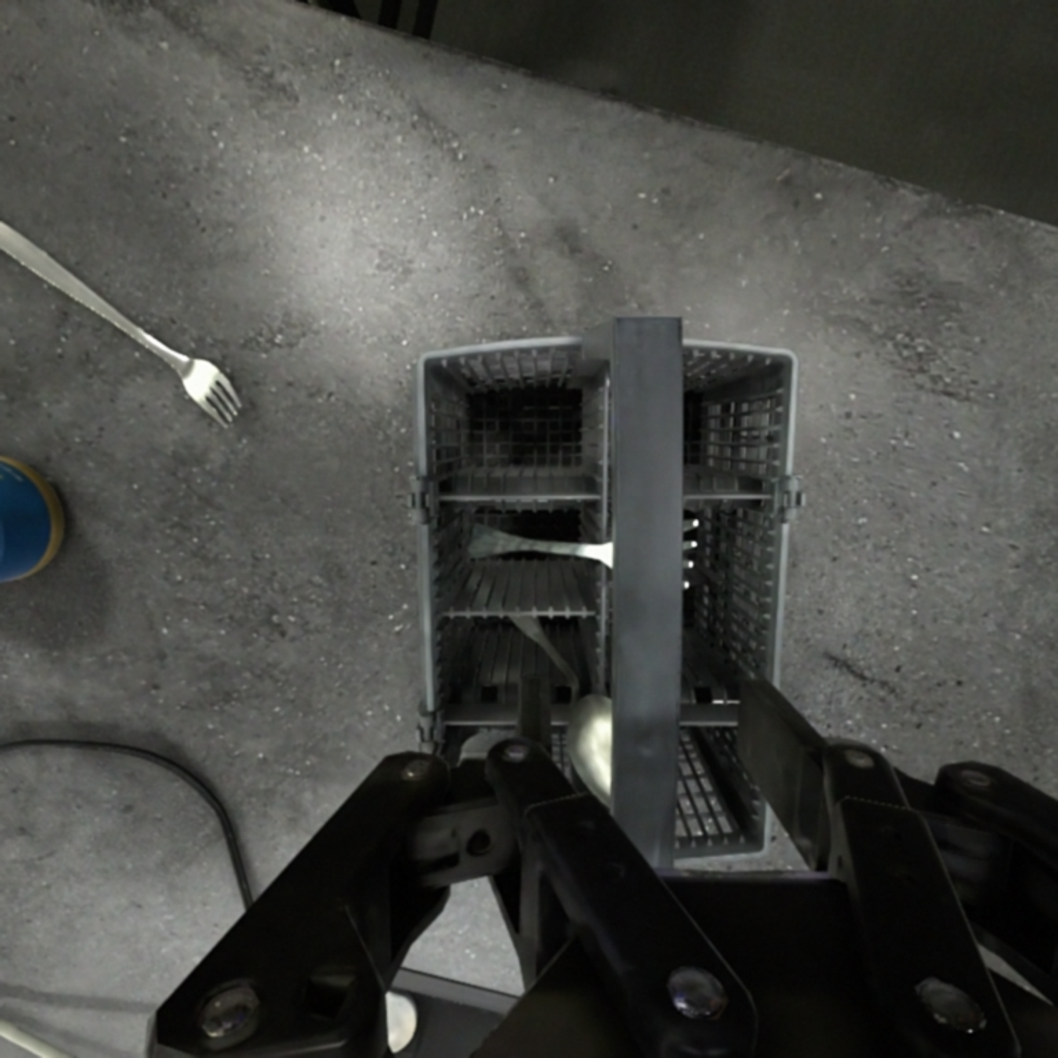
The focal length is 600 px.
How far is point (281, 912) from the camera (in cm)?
7.5
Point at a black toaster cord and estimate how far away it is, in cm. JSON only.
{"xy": [244, 894], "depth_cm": 39.2}
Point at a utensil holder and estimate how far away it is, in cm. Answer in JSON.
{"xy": [666, 683], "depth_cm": 14.6}
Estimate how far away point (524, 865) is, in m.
0.094
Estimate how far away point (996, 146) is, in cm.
120.0
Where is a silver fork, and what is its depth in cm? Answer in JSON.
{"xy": [199, 369], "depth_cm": 34.6}
